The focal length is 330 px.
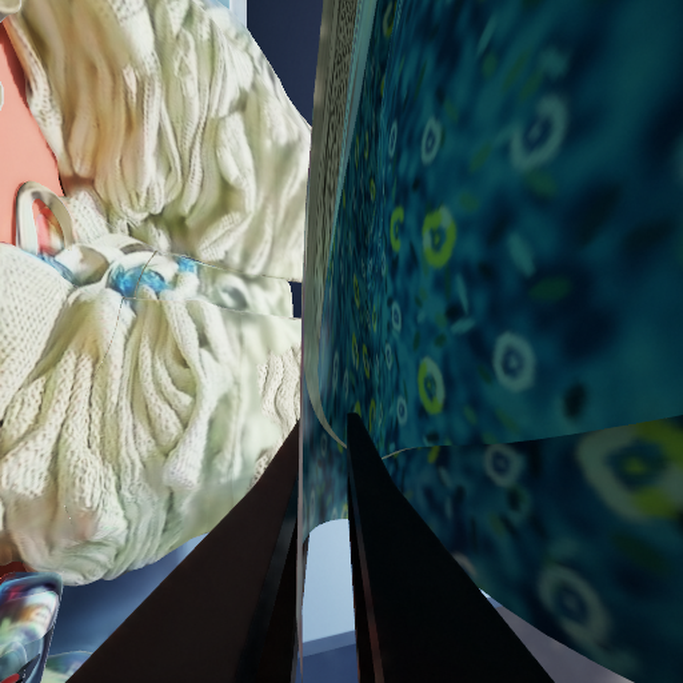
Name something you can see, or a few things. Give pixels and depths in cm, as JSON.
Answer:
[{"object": "heaped bag", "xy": [99, 400], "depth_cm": 46.4}]

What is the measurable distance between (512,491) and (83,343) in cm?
60.3

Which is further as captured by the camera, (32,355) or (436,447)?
(32,355)

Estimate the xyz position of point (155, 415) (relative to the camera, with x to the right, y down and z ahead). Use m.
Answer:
(-0.270, 0.107, 0.478)

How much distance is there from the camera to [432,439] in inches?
4.20

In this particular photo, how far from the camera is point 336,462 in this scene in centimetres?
11.7

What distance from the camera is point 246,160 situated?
0.661 metres

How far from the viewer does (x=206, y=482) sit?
487mm

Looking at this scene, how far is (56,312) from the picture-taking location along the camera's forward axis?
0.497m

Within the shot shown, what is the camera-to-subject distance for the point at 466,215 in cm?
8.2

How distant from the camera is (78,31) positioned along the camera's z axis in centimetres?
46.7

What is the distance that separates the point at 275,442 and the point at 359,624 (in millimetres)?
485

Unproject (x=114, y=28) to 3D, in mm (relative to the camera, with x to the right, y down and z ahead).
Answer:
(-320, -440, 463)

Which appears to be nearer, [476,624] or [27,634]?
[476,624]

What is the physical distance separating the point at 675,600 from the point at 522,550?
0.027m

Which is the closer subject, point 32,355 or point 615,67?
point 615,67

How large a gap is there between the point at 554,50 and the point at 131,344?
0.623 m

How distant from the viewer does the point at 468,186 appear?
80 millimetres
